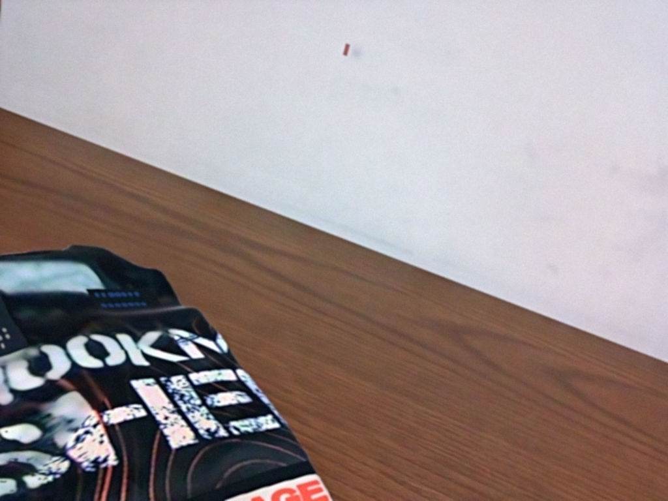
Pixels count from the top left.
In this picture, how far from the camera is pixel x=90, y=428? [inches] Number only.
11.4
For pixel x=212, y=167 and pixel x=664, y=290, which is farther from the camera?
pixel x=212, y=167
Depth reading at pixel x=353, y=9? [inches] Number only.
22.6
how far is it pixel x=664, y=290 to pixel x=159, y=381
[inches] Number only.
17.1
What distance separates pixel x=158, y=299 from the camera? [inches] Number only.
16.4
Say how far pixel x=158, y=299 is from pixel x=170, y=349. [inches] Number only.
2.5
